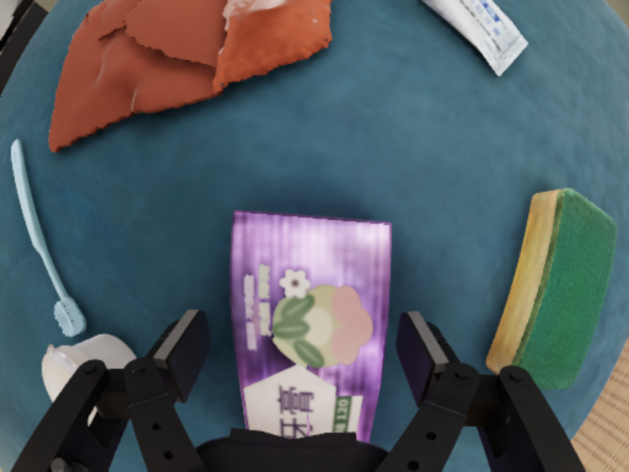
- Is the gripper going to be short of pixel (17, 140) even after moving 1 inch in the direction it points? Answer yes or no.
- Yes
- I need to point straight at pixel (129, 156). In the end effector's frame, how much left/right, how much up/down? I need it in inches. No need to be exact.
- It's 4 inches left and 3 inches up in the gripper's frame.
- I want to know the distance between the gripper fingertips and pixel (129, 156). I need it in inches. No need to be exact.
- 5 inches.
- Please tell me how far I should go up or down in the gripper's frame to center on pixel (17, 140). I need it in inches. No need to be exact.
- Shift 5 inches up.
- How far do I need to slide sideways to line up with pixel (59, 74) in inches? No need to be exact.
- 8 inches left to line up with pixel (59, 74).
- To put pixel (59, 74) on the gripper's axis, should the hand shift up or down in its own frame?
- It's up in the gripper's frame.
